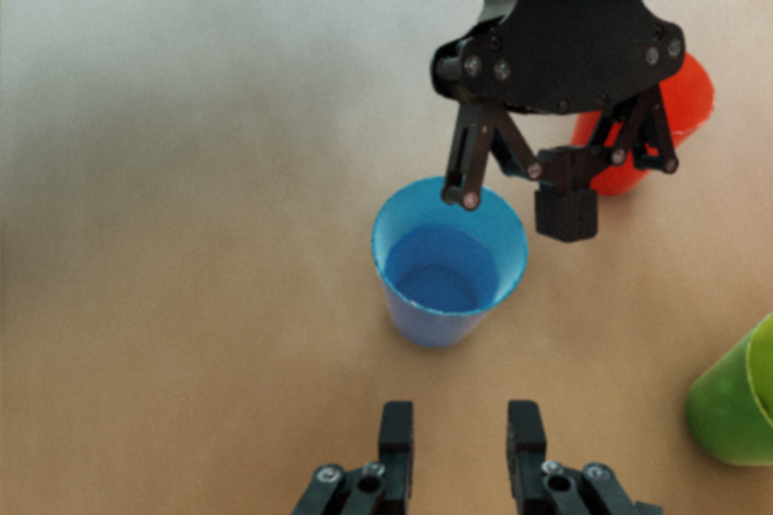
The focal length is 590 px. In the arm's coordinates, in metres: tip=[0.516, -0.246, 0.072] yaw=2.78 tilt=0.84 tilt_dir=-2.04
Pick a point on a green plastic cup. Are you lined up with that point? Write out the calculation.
Green plastic cup: at (752, 415)
Spot straight below the gripper: (415, 489)
Offset right in the picture ≈ 0.149 m
Offset up in the picture ≈ 0.027 m
Picture right, in the arm's axes = (cos(yaw), sin(yaw)) = (cos(2.78), sin(2.78)) = (-0.935, 0.354)
Picture up, in the arm's axes = (-sin(yaw), cos(yaw)) = (-0.354, -0.935)
Move = offset right * picture right + offset up * picture up = 0.149 * (-0.935, 0.354) + 0.027 * (-0.354, -0.935) = (-0.149, 0.028) m
New position = tip + move = (0.516, -0.246) + (-0.149, 0.028) = (0.367, -0.218) m
Length of the move = sqrt((-0.149)^2 + 0.028^2) = 0.152 m
Lined up (within 0.02 m)? 0.152 >= 0.02, so no
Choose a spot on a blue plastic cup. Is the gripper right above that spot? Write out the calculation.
Blue plastic cup: at (481, 253)
Spot straight below the gripper: (415, 489)
Offset right in the picture ≈ 0.030 m
Offset up in the picture ≈ 0.117 m
Picture right, in the arm's axes = (cos(yaw), sin(yaw)) = (cos(2.78), sin(2.78)) = (-0.935, 0.354)
Picture up, in the arm's axes = (-sin(yaw), cos(yaw)) = (-0.354, -0.935)
Move = offset right * picture right + offset up * picture up = 0.030 * (-0.935, 0.354) + 0.117 * (-0.354, -0.935) = (-0.069, -0.099) m
New position = tip + move = (0.516, -0.246) + (-0.069, -0.099) = (0.447, -0.345) m
Length of the move = sqrt((-0.069)^2 + (-0.099)^2) = 0.121 m
Lined up (within 0.02 m)? 0.121 >= 0.02, so no
